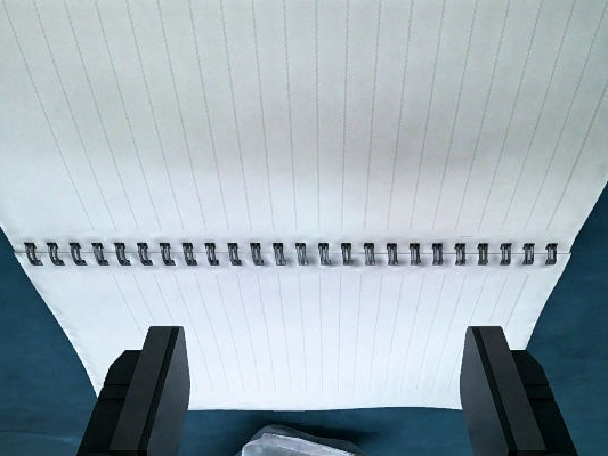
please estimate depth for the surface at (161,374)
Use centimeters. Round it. The surface at (161,374) sits about 14 cm away.
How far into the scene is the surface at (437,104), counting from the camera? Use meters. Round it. 0.20 m, roughly.
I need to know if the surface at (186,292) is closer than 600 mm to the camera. yes
